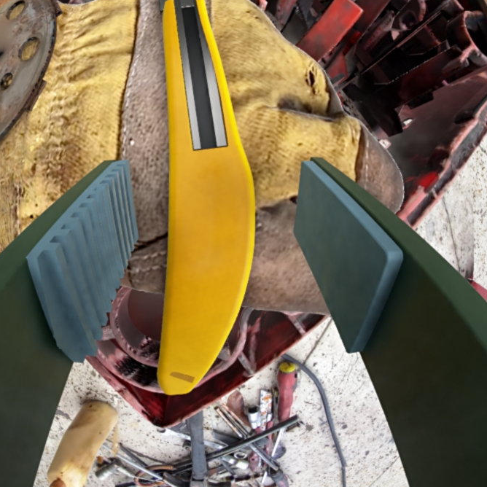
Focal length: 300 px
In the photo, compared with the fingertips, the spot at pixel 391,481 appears lower.
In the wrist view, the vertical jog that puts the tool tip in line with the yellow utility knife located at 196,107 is 23 mm up.
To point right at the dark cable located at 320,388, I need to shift 176 mm to the right and 384 mm down.
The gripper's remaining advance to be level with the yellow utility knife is 20 mm.
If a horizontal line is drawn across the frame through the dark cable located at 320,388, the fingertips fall above it.
